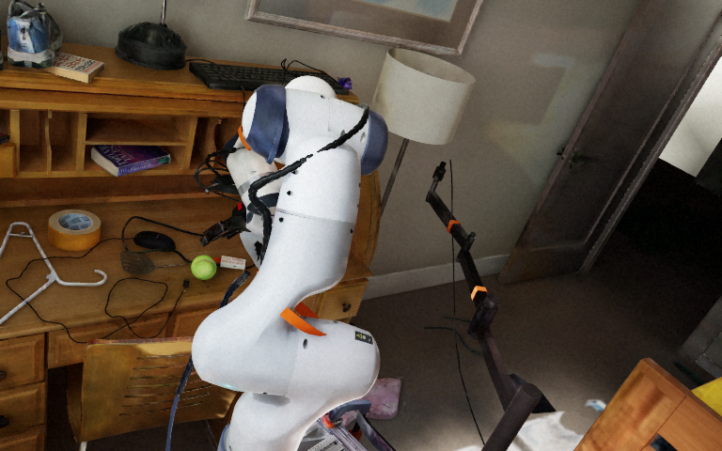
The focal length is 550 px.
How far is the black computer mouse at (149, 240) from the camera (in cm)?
138.9
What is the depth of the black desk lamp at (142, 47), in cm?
139.8
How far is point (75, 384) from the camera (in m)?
1.441
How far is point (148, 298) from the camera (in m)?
1.303
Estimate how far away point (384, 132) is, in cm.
81.3
